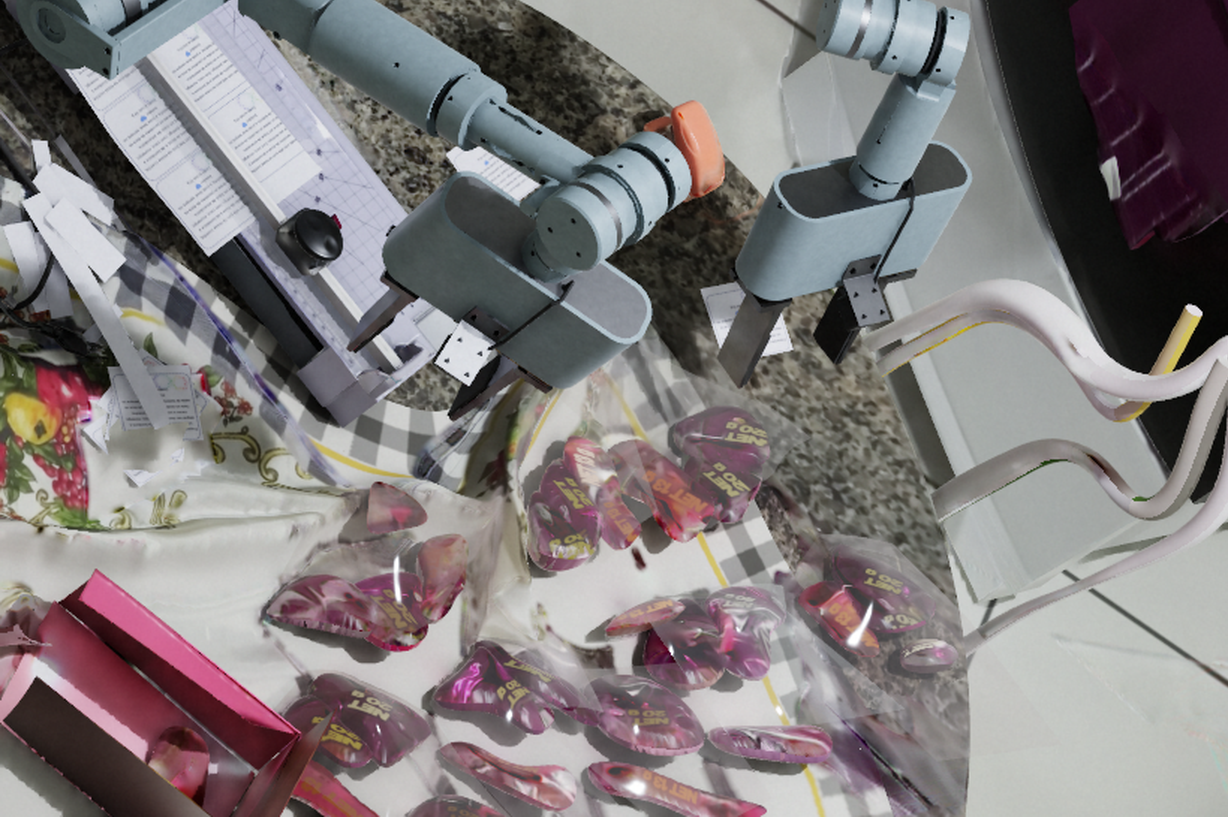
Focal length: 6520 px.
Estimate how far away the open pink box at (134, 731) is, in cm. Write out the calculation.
Physical span ~ 12.0 cm
Endpoints: (94, 801), (188, 640)
Span in pixels = sqrt((188 - 94)**2 + (801 - 640)**2) = 186 px
Depth = focal length * physical span / span in pixels = 6520 * 12.0 / 186 = 420.6 cm
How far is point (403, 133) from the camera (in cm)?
455.4
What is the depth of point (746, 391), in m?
4.629
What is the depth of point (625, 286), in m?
4.150
